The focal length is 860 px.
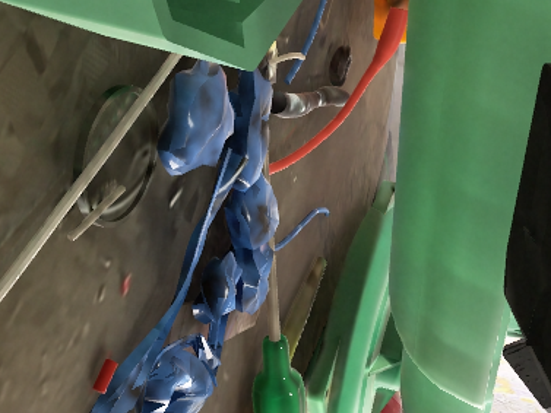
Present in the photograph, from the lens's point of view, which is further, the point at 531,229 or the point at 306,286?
the point at 306,286

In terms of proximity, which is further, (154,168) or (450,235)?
(154,168)

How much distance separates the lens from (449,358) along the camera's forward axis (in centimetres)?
13.4

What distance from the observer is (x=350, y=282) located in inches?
16.18

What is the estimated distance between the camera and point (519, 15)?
9.1cm

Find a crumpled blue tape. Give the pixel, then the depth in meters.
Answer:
(196, 89), 0.221 meters

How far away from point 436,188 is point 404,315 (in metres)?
0.03

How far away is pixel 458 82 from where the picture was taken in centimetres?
10.2

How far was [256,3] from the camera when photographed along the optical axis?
0.12 meters

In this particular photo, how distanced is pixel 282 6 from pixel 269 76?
15.5 centimetres

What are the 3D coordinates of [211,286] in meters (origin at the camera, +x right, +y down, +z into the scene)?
(-0.020, 0.025, 0.269)

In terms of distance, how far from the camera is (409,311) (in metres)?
0.14

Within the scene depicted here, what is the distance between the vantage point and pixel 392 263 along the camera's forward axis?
5.57 inches

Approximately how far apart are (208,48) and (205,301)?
17.2cm

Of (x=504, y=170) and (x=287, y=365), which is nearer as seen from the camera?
(x=504, y=170)

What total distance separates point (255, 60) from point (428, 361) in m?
0.06

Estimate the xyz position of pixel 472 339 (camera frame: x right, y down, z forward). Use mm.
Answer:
(29, 20, 127)

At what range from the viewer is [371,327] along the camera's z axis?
1.379ft
